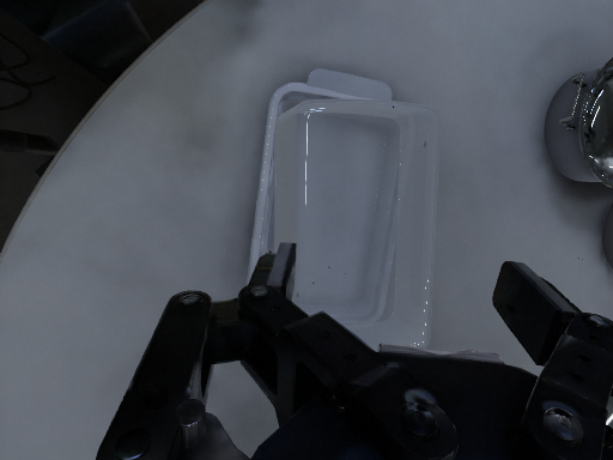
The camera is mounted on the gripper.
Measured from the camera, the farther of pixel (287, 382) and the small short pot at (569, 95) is the small short pot at (569, 95).
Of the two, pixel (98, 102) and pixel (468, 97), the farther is pixel (468, 97).
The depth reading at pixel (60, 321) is 0.249 metres.
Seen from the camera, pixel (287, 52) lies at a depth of 0.253 metres.
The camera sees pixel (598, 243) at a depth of 0.331 metres.
